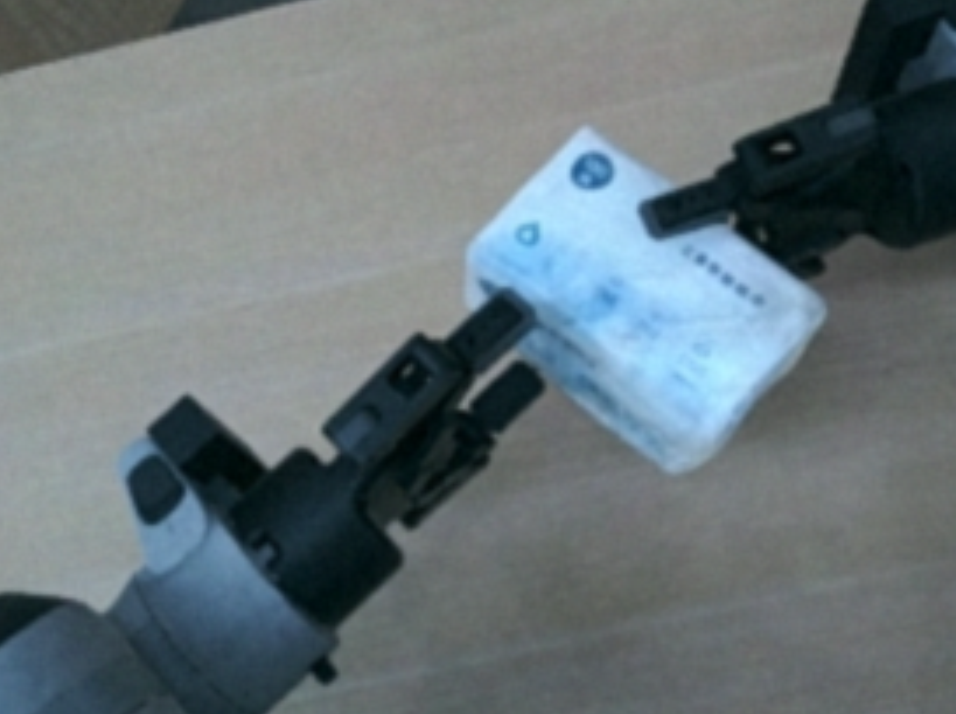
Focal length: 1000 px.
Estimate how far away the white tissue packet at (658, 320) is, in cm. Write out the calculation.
Physical size ≈ 14.5 cm
Edge pixels: (507, 204), (759, 397)
Apparent size = sqrt((759 - 507)^2 + (397 - 204)^2) = 317 px
Distance = focal length * physical size / apparent size = 1000 * 14.5 / 317 = 45.7 cm
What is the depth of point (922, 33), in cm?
48.2
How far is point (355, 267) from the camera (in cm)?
73.3
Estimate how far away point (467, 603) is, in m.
0.633
